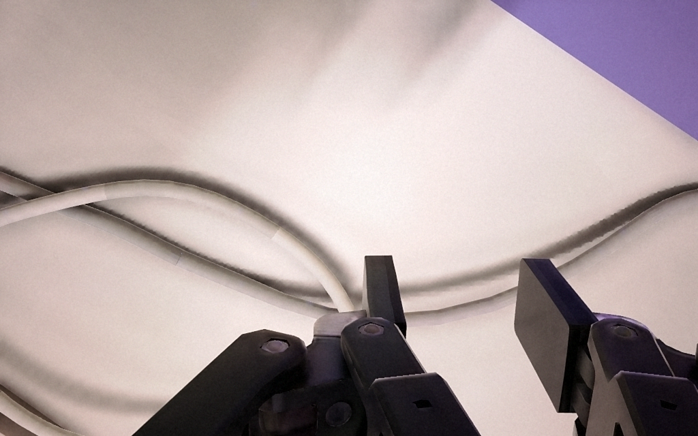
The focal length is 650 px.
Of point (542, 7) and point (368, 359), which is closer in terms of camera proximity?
point (368, 359)

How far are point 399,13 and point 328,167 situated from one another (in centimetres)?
7.5

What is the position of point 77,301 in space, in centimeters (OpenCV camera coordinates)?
(-13.7, 4.2, 32.8)

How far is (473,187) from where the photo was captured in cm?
30.8

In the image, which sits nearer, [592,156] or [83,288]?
[592,156]

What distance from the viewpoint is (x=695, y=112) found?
11.51 inches

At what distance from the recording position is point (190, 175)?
0.995 ft

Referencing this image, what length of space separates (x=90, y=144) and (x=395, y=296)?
0.676ft

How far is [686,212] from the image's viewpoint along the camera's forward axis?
12.41 inches

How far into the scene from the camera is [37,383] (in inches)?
13.66

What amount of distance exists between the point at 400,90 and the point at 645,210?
0.438 ft

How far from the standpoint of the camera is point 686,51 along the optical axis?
283 millimetres

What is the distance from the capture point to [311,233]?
31.6cm

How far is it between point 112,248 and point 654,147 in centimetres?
26.2

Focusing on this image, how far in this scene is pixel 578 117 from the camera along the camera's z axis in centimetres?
29.6

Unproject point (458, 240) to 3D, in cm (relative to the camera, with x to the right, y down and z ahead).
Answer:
(5.4, 1.1, 31.9)

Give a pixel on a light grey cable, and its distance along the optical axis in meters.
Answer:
(142, 235), 0.307 meters

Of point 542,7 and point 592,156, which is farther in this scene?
point 592,156
